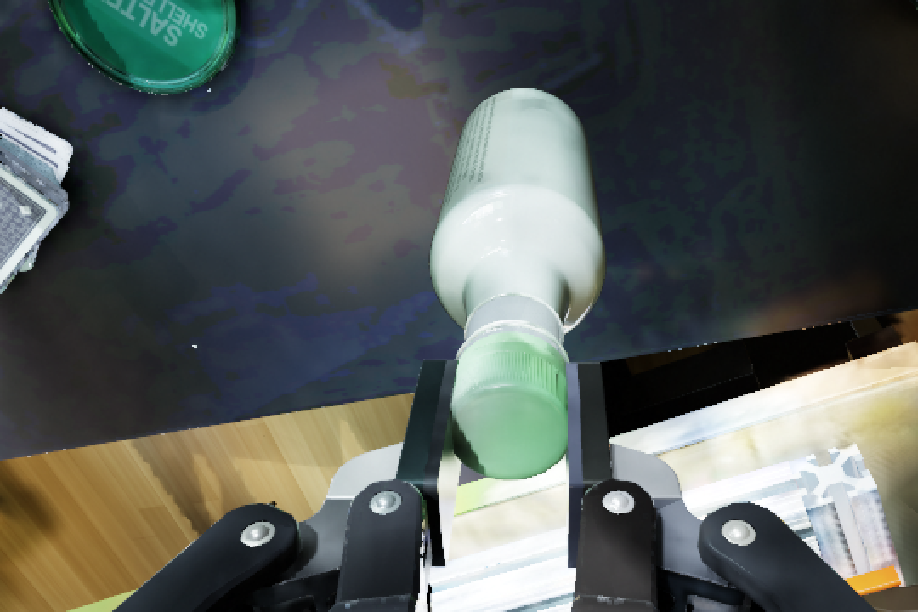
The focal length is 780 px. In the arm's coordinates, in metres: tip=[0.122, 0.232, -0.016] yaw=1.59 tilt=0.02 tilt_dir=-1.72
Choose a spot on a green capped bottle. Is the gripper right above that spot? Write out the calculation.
Green capped bottle: at (514, 160)
Spot straight below the gripper: (516, 345)
Error right in the picture ≈ -0.002 m
Error up in the picture ≈ 0.027 m
Picture right, in the arm's axes = (cos(yaw), sin(yaw)) = (cos(1.59), sin(1.59)) = (-0.019, 1.000)
Picture up, in the arm's axes = (-sin(yaw), cos(yaw)) = (-1.000, -0.019)
Move = error right × picture right + error up × picture up = -0.002 × (-0.019, 1.000) + 0.027 × (-1.000, -0.019) = (-0.027, -0.003) m
Target = tip + move = (0.122, 0.232) + (-0.027, -0.003) = (0.095, 0.229) m
Distance to move = √((-0.027)² + (-0.003)²) = 0.027 m
Lined up (within 0.02 m)? 0.027 ≥ 0.02, so no
